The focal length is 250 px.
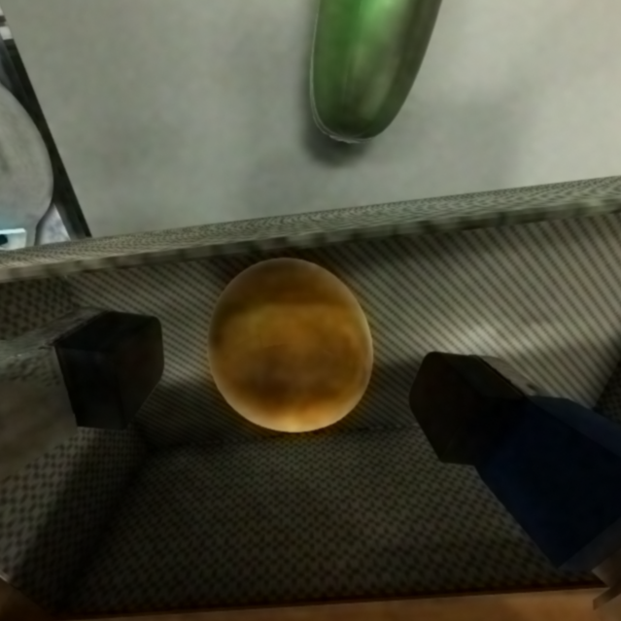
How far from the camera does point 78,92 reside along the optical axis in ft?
0.472

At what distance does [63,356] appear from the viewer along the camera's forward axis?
0.035 metres

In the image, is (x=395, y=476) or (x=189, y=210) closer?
(x=395, y=476)

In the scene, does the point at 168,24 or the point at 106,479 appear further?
the point at 168,24

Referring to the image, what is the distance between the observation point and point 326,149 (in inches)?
6.77

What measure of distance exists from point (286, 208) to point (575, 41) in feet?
0.626

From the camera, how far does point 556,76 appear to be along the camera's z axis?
173mm

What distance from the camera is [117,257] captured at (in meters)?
0.035

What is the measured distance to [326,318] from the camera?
0.188 ft

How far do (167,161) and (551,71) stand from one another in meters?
0.245

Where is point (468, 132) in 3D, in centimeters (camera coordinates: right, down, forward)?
(10.0, -11.5, 17.9)

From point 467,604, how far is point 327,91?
196mm

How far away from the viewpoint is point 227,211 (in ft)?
0.587

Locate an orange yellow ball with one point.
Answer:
(260,352)

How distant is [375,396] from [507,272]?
0.085 metres

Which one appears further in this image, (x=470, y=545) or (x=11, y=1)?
(x=11, y=1)

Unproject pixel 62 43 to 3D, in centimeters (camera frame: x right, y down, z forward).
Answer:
(-14.4, -15.3, 13.5)

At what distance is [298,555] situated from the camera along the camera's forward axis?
9.6 cm
